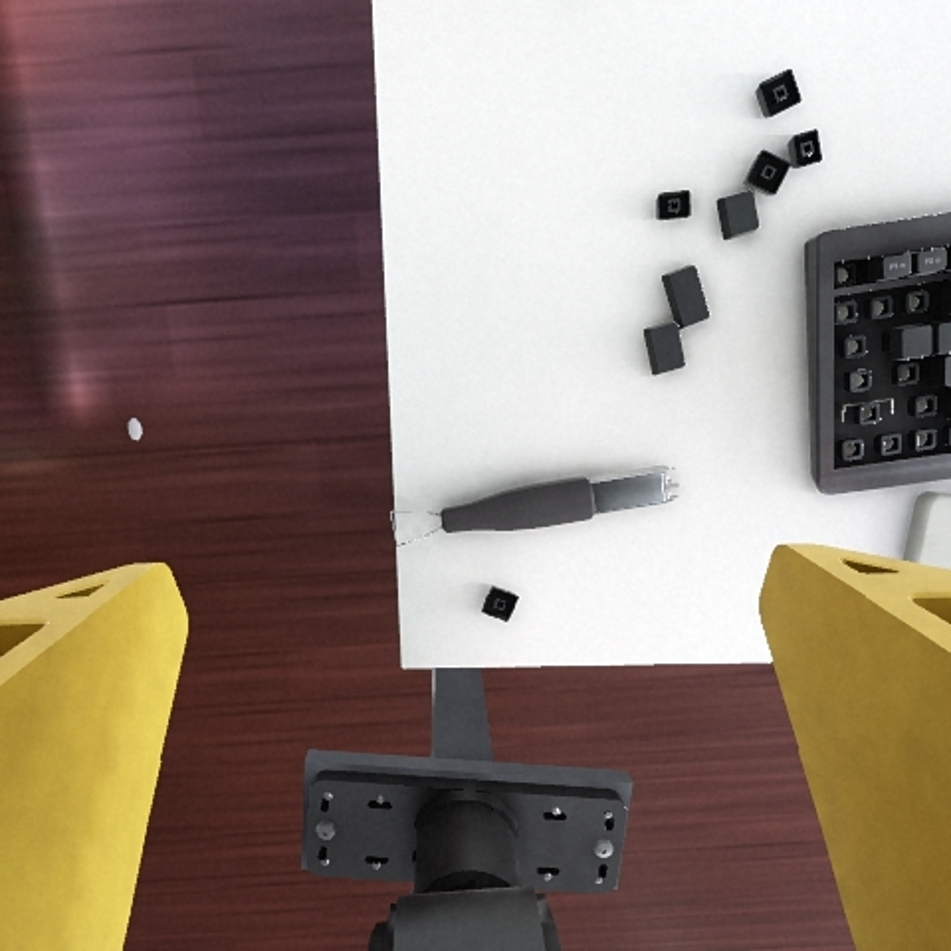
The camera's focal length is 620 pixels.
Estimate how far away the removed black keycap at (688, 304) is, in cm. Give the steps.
Physical size ~ 3.1 cm
Endpoints: (677, 269), (694, 324)
Size in the image = sqrt((694 - 677)**2 + (324 - 269)**2) = 58 px
Depth = focal length * physical size / size in the image = 620 * 3.1 / 58 = 33.1 cm
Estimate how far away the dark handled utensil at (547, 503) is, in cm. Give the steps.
Physical size ~ 13.1 cm
Endpoints: (442, 521), (671, 483)
Size in the image = sqrt((671 - 442)**2 + (521 - 483)**2) = 232 px
Depth = focal length * physical size / size in the image = 620 * 13.1 / 232 = 35.0 cm
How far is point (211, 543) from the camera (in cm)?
113.8
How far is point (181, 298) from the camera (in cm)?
105.8
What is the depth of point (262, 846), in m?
1.256
